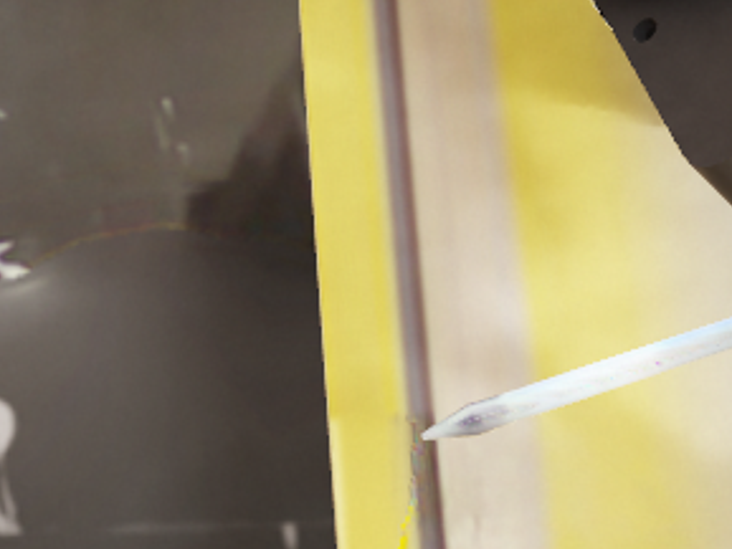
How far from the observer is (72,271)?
1.57 m

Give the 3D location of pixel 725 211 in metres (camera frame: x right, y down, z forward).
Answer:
(0.071, -0.012, 0.857)

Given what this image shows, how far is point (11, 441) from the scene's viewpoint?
1509mm

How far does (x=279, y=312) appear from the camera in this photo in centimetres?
155.2

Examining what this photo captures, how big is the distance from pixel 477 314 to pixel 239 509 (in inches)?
25.78

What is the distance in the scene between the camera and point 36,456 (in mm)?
1504

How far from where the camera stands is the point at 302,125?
162.2 cm

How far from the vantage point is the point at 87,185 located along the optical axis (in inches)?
63.01

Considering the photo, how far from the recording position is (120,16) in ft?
5.47

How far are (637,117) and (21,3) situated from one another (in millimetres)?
822

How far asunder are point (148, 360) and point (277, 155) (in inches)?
4.49

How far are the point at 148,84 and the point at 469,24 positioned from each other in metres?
0.75

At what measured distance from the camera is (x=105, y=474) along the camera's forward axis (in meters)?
1.50

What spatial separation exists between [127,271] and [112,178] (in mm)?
50

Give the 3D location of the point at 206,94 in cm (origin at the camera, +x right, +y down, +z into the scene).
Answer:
(-6.0, -6.8, 163.5)

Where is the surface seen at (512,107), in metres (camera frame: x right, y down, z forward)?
(0.030, -0.034, 0.879)

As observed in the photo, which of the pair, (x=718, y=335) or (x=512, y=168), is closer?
(x=718, y=335)

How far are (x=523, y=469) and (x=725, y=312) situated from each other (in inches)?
2.24

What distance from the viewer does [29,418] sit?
59.73 inches
